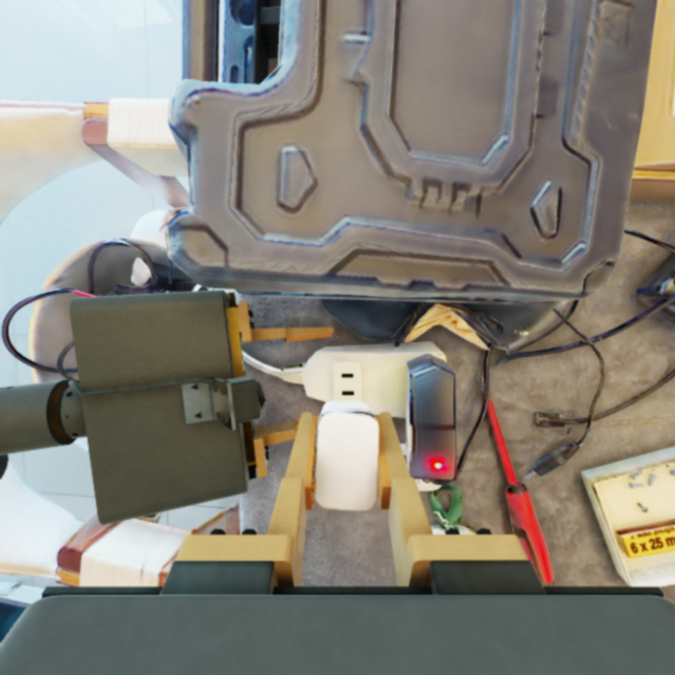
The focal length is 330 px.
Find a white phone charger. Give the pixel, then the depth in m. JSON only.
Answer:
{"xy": [354, 485], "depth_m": 0.121}

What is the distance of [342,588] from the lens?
0.076m

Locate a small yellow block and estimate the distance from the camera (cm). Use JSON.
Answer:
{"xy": [630, 539], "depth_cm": 23.7}

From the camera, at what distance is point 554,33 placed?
15.0 cm

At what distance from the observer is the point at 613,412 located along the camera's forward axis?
0.240 m

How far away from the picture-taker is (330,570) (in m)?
0.286

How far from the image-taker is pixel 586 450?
0.247m

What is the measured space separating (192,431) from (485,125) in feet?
0.756

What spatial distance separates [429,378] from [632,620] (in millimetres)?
127

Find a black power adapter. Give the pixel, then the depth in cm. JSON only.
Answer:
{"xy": [433, 379], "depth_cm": 18.7}

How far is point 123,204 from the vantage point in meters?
1.108

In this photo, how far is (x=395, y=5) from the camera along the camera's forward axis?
0.136 m

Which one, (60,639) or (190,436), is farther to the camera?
(190,436)

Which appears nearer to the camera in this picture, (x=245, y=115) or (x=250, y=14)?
(x=245, y=115)

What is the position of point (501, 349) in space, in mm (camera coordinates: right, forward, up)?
(125, 254, -9)

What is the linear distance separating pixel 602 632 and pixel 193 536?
0.087m

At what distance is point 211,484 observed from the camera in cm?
21.7

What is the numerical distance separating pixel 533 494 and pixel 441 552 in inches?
8.99

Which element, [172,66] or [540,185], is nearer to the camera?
[540,185]

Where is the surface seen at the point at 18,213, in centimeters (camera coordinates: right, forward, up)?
(-111.7, 117.3, 43.2)
